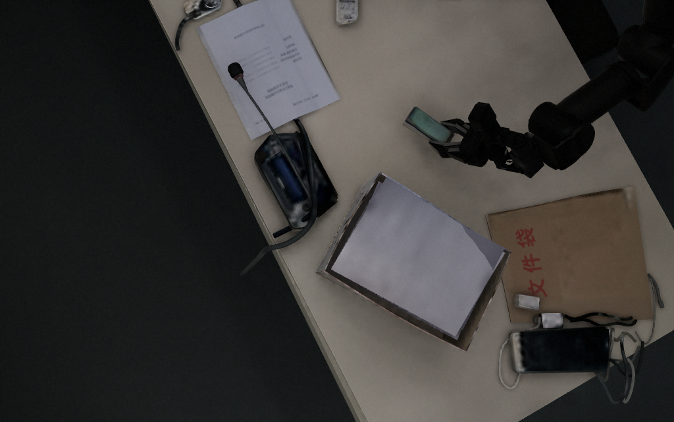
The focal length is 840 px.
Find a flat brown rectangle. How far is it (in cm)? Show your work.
Location: (578, 244)
Endpoints: (559, 199), (576, 317)
Span in pixels = √((576 − 559)² + (317 − 199)²) = 119 px
Physical span ≈ 27.2 cm
Depth = focal length × physical span ÷ span in pixels = 840 × 27.2 ÷ 119 = 192.0 cm
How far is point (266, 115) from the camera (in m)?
1.876
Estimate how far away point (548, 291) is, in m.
1.918
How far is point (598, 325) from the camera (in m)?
1.919
